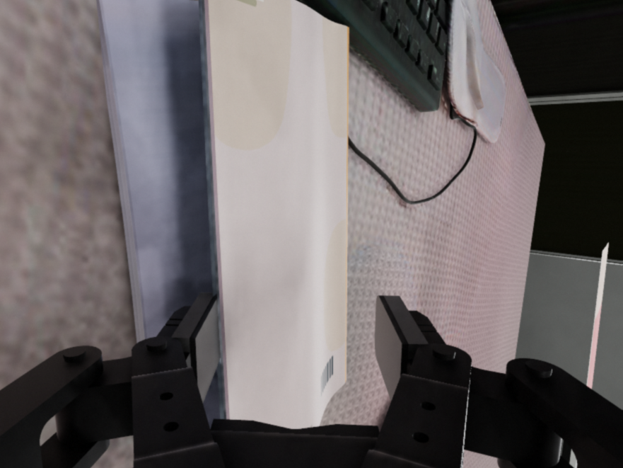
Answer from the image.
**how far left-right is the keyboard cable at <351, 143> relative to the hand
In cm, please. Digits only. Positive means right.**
+3.1

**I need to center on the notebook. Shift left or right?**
left

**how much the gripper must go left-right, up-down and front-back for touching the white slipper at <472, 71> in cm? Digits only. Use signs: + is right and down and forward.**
+15.0, -11.3, +29.6

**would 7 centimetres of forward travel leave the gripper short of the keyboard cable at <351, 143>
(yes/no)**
yes

